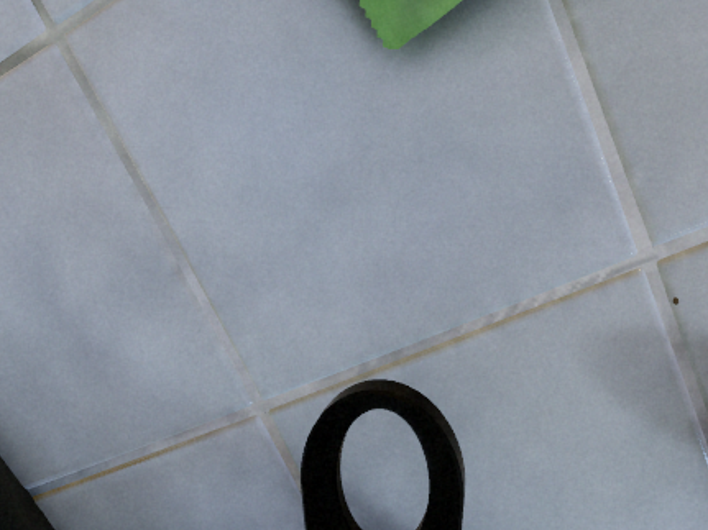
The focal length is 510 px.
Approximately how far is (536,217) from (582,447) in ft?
0.205

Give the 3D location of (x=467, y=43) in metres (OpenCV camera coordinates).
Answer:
(0.026, -0.049, 0.116)

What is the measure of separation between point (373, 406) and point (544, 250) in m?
0.072

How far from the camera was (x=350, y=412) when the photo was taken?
6.9 centimetres

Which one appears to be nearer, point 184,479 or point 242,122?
point 242,122

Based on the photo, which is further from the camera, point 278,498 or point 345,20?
point 278,498

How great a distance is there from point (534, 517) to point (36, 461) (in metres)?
0.159

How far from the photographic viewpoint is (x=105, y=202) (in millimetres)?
148

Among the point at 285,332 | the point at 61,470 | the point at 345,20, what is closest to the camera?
the point at 345,20

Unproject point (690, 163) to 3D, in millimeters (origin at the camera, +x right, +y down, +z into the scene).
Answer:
(75, -23, 109)

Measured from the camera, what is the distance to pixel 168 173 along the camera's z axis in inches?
5.56

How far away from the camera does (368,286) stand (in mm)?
134

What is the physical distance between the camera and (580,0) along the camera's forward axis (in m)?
0.109

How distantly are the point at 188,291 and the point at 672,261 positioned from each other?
0.125m

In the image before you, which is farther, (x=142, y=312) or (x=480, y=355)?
(x=142, y=312)

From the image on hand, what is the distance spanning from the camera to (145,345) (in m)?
0.155

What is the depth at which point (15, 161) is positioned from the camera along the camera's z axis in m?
0.152

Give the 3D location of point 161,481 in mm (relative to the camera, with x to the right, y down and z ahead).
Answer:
(-60, 69, 165)

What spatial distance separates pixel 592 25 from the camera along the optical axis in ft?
0.359

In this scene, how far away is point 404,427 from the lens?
14.0cm

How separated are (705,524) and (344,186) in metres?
0.130

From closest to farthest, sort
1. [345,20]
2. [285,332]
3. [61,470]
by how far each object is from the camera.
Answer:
1. [345,20]
2. [285,332]
3. [61,470]

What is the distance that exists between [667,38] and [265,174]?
0.096 meters
